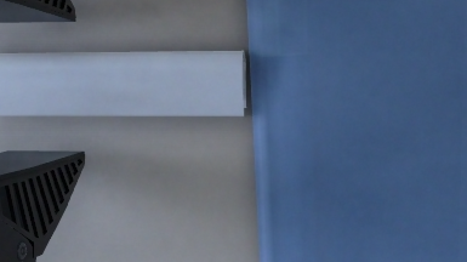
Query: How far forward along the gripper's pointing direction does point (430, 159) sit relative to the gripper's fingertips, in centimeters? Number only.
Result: 0.7
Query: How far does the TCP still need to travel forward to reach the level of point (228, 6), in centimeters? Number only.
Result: 1.1
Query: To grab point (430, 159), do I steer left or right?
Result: right
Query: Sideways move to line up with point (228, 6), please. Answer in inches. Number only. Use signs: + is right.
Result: 2.4
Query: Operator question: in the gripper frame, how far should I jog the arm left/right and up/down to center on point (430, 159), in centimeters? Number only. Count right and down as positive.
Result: 13.0, 2.3
